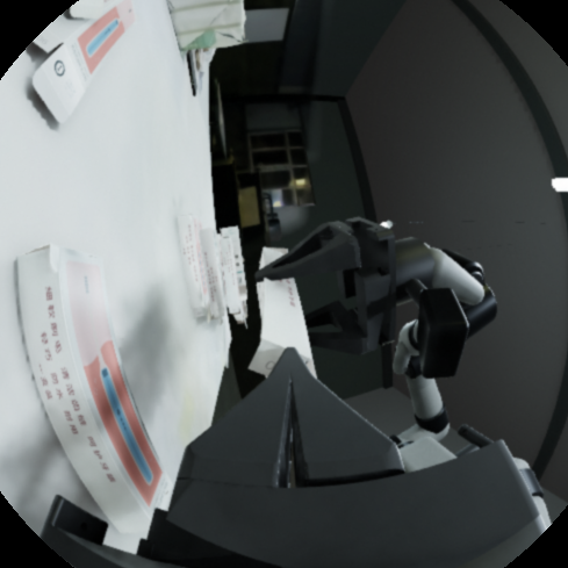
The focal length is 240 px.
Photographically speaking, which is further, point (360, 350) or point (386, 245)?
point (360, 350)

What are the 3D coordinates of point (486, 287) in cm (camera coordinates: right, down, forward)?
(23.7, 0.4, 21.8)

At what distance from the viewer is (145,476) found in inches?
3.93

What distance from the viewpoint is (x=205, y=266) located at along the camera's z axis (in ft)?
1.604

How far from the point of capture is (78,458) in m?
0.070

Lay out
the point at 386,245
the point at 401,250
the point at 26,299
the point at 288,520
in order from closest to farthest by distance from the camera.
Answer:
the point at 288,520 → the point at 26,299 → the point at 386,245 → the point at 401,250

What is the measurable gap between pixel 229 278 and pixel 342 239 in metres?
0.452

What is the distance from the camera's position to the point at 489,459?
0.027 meters

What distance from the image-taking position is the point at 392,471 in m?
0.032

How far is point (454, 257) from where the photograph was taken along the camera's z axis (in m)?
0.206

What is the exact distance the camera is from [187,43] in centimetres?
33.2

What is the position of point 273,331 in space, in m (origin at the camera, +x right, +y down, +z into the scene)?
(-0.005, 0.024, 0.119)

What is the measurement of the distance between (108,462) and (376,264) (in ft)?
0.734

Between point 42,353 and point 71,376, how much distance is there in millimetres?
19

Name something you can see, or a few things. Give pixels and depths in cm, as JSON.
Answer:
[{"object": "folded box", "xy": [128, 472], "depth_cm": 8.6}]

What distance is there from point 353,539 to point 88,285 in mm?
148

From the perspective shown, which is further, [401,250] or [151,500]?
[401,250]

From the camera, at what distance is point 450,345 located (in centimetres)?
10.5
